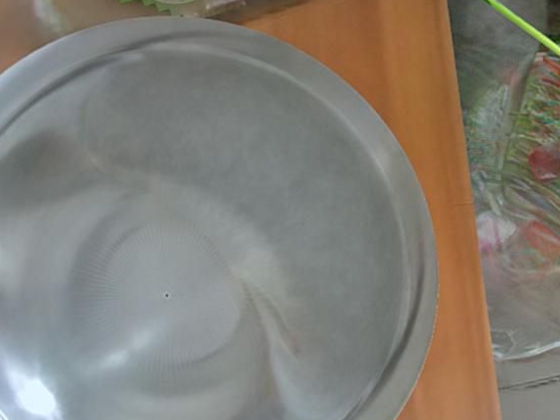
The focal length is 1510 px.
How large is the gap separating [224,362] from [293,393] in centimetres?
5.3

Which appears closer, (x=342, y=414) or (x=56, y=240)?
(x=342, y=414)

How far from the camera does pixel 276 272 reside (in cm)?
107.7

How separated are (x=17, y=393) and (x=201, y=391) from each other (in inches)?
5.02

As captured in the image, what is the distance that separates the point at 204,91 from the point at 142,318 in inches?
6.52

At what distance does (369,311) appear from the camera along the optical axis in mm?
1037

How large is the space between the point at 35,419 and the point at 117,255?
5.27 inches

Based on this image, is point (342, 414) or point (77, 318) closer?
point (342, 414)

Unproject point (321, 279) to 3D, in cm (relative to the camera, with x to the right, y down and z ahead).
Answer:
(3.0, 4.9, 107.6)

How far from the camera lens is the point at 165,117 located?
3.546ft

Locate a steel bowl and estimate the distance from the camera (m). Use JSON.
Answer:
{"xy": [38, 295], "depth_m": 1.053}

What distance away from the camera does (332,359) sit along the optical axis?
1.049 meters

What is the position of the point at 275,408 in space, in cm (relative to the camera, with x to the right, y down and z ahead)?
(-0.3, 13.7, 104.6)

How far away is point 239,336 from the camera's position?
1.061m

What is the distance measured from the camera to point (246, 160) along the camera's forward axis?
109.2cm

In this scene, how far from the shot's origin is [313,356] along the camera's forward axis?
3.475 feet

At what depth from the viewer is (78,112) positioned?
3.451ft
